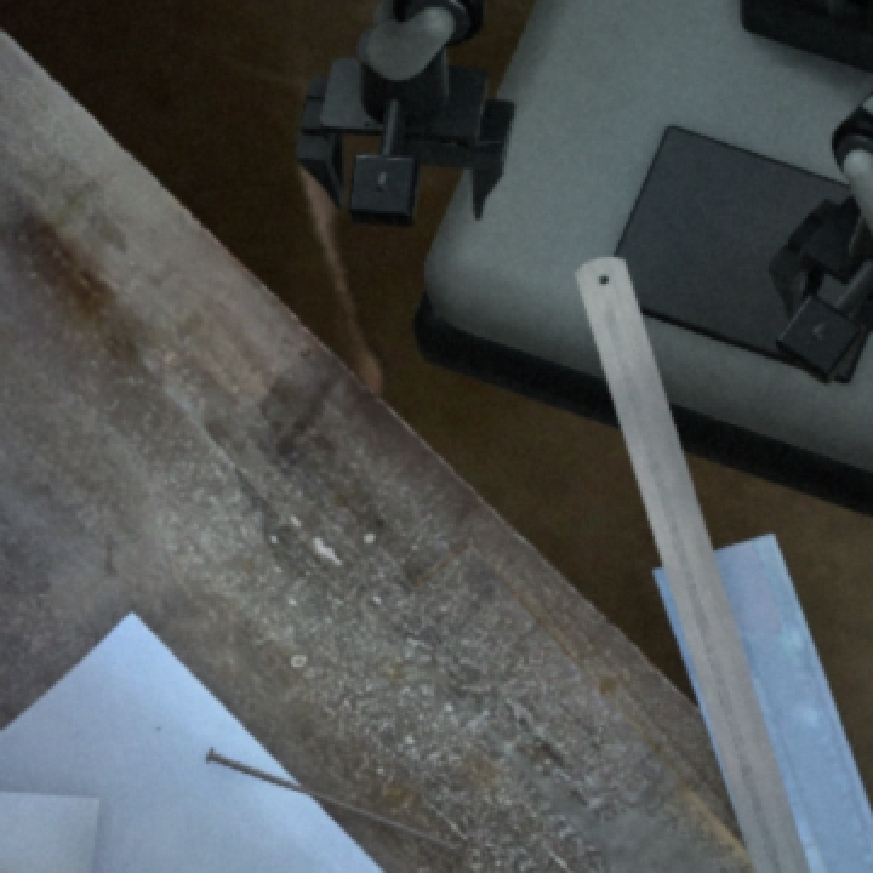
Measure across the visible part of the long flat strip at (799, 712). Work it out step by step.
Physical span ≈ 4.2 cm
Edge pixels: (766, 723), (834, 701)
Span in the image = √((834 - 766)² + (723 - 701)²) = 71 px
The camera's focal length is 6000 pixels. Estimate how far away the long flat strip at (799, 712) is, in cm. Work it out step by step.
Distance from the camera = focal length · physical span / span in the image = 6000 · 4.2 / 71 = 354.9 cm
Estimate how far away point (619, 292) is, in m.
3.595
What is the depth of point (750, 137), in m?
4.494
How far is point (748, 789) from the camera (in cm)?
348.3
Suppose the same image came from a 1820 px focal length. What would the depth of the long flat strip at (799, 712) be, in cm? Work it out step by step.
Distance from the camera = focal length · physical span / span in the image = 1820 · 4.2 / 71 = 107.7 cm
